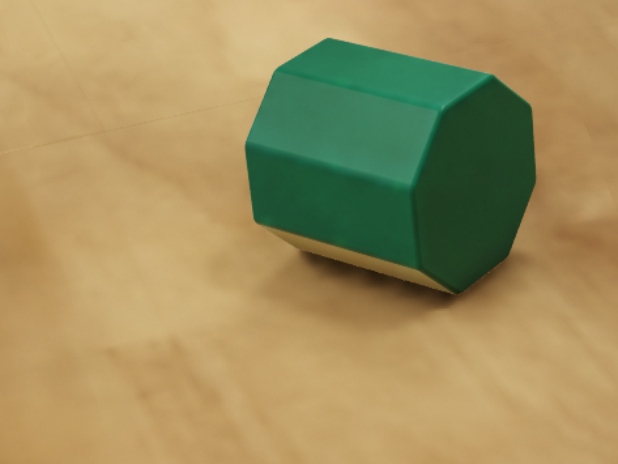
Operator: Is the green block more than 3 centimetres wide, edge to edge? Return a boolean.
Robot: true
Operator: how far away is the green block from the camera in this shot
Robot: I'd say 40.7 centimetres.
